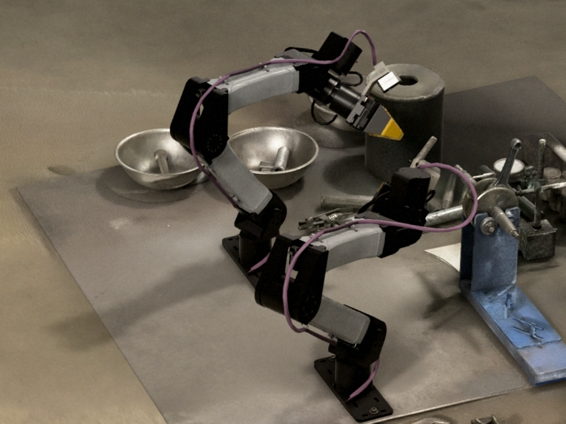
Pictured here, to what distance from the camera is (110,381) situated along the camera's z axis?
3.855 meters

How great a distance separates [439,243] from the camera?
4.263m

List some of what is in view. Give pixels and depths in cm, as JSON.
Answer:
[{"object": "dial indicator stand", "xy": [529, 176], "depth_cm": 415.8}, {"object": "short metal sleeve", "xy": [282, 163], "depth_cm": 444.0}, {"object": "blue stand", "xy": [486, 294], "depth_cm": 403.6}]

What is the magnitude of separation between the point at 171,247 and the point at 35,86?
0.777 meters

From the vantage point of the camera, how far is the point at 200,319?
402.8cm

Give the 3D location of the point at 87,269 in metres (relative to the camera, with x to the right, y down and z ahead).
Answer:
(-0.375, 0.110, 4.183)

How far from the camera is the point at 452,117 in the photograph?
4.724 metres

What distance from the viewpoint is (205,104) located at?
3905mm

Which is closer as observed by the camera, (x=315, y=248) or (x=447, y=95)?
(x=315, y=248)

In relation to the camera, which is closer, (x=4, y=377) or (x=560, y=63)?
(x=4, y=377)

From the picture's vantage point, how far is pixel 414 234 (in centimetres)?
376.2

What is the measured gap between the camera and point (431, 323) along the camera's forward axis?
13.165 ft

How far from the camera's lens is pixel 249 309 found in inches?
159.71

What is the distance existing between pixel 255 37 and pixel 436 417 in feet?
5.109

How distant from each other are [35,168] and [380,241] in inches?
43.57

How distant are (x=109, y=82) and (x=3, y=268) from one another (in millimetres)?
808

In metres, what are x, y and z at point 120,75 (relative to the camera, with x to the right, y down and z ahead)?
(-0.365, -0.308, 4.908)

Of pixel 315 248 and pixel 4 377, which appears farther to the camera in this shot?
pixel 4 377
